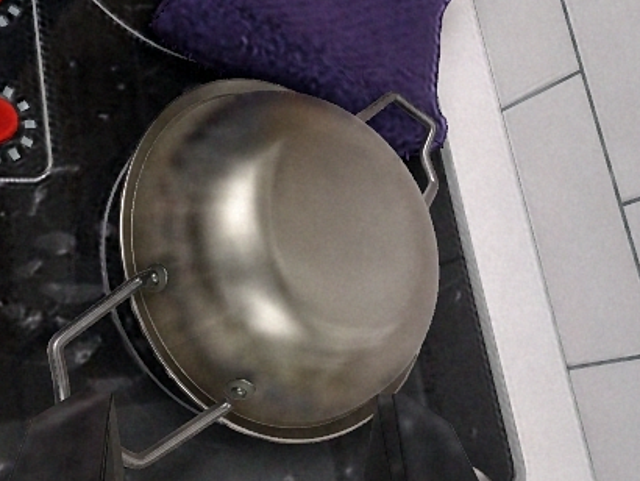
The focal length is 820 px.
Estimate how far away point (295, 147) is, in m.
0.196
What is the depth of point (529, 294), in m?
0.294
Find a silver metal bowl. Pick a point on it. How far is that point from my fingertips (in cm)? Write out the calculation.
Where the fingertips would meet: at (240, 446), depth ~ 12.9 cm
Silver metal bowl: at (283, 277), depth ~ 18.4 cm
Forward = object depth - fingertip depth = 18.4 - 12.9 = 5.5 cm
Right of the fingertips ~ 1.1 cm
Down from the fingertips ~ -2.2 cm
Total distance = sqrt(forward**2 + right**2 + down**2) = sqrt(5.5**2 + 1.1**2 + (-2.2)**2) = 6.0 cm
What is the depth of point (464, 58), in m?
0.314
